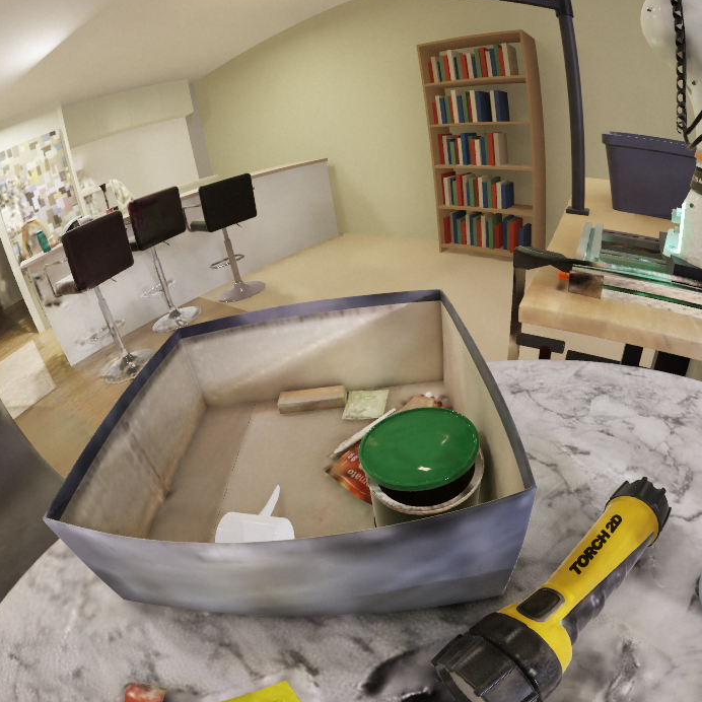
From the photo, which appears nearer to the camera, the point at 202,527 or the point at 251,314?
the point at 202,527

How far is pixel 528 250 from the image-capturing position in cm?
50.6

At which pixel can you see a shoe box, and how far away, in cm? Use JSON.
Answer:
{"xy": [198, 467], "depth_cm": 37.8}

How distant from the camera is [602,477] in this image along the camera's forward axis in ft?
0.939

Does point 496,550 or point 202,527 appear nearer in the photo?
point 496,550

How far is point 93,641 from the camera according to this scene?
0.205m

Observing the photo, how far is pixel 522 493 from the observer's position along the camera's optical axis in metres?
0.162

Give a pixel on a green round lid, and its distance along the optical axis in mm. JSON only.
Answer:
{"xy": [408, 436], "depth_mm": 281}

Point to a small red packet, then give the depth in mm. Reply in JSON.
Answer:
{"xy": [149, 695], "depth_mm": 168}

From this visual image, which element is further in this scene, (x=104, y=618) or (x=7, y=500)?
(x=7, y=500)

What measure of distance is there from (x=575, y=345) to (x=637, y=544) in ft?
5.791

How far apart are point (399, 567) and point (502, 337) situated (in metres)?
1.830

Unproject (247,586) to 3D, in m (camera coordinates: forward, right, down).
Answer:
(0.198, -0.063, 0.142)

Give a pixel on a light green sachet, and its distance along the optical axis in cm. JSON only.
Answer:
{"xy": [365, 399], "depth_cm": 43.0}

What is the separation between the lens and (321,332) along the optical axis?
0.428 meters

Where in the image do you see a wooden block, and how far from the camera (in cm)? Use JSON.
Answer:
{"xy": [320, 400], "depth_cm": 42.8}

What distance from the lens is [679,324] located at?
37.0 cm

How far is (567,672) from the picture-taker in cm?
15.8

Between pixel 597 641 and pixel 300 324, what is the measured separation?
1.328 ft

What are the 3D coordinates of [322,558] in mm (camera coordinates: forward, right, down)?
(174, -15, 104)

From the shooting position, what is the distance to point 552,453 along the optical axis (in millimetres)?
324

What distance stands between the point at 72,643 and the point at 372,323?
439 mm
